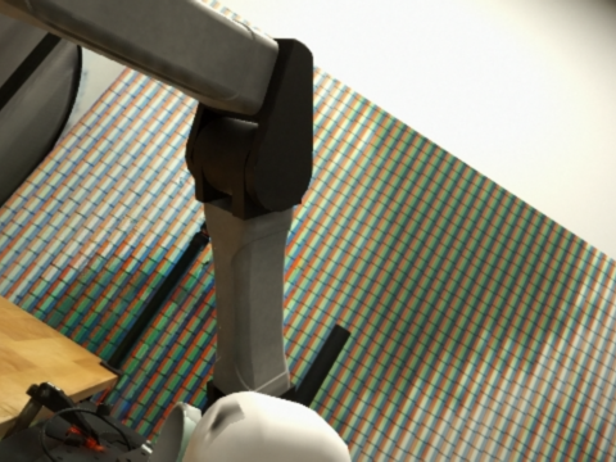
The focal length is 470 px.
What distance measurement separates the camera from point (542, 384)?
1447 mm

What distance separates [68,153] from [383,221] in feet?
3.16

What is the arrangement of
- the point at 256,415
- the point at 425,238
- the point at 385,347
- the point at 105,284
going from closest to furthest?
the point at 256,415, the point at 105,284, the point at 385,347, the point at 425,238

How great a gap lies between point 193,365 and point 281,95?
43.40 inches

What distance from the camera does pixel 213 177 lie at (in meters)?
0.38

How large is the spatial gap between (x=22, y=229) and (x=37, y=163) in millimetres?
310

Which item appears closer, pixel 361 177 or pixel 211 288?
pixel 211 288

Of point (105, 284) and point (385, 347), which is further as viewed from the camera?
point (385, 347)

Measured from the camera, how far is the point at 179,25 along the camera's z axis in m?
0.29

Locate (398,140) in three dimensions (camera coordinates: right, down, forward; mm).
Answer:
(303, -303, 1565)

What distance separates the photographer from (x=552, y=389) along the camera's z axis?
144.9 cm

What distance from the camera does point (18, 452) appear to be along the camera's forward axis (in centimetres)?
47.1

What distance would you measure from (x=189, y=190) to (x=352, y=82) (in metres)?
0.75

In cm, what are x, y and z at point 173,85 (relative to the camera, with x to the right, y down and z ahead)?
(-9.1, -9.9, 31.8)

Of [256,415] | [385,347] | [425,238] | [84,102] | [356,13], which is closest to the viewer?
[256,415]

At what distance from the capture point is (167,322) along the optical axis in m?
1.30

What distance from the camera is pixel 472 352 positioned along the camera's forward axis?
143.4cm

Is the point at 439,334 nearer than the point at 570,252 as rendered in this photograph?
Yes

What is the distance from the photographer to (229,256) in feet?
1.28

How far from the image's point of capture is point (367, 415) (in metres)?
1.34

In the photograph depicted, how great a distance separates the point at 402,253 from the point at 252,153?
1.19 m

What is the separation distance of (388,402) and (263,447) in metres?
1.24

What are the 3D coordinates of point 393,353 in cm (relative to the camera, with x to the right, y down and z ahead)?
(25.4, 36.4, 139.1)
